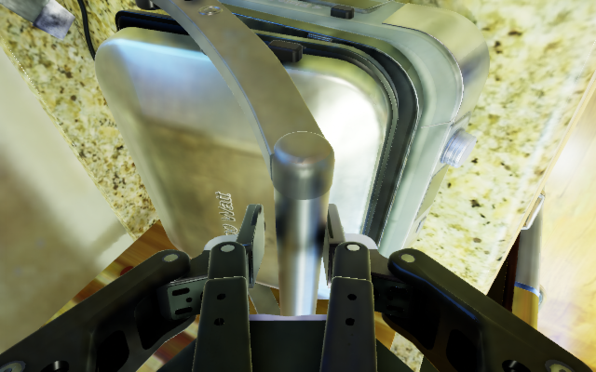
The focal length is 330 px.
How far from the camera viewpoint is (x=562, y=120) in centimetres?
27.1

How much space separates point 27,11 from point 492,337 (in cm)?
51.0

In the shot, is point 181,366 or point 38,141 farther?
point 38,141

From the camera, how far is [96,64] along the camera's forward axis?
24.6 cm

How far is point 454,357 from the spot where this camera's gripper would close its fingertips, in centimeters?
8.8

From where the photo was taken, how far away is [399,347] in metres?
0.58

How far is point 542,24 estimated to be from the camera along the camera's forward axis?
0.24 meters

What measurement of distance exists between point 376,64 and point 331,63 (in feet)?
0.10

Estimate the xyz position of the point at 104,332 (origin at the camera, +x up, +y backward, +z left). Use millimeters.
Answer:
(-39, -88, 51)

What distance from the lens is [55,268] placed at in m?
0.60

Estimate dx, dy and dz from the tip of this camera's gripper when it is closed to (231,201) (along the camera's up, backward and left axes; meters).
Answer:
(0.005, -0.106, 0.051)

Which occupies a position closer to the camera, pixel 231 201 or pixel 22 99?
pixel 231 201

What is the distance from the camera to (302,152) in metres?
0.10

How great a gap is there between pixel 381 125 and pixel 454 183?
7.54 inches

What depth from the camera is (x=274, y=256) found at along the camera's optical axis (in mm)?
311

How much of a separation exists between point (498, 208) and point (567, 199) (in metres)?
1.16

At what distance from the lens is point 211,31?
179mm

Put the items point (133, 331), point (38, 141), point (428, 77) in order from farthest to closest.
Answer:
point (38, 141) → point (428, 77) → point (133, 331)

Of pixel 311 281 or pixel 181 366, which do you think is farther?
pixel 311 281

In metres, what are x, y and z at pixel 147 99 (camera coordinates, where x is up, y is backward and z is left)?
(0.061, -0.233, 0.105)

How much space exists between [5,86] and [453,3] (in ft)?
1.87

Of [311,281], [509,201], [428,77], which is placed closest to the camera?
[311,281]

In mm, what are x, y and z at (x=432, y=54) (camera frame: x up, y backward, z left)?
(86, -218, -88)

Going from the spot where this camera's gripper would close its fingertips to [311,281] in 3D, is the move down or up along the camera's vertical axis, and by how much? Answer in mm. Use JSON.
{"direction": "down", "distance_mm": 26}

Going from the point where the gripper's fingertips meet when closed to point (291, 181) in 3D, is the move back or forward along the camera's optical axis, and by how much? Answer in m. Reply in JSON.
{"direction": "back", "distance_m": 0.058}

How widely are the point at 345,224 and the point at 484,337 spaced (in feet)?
0.64

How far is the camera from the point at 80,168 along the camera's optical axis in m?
0.59
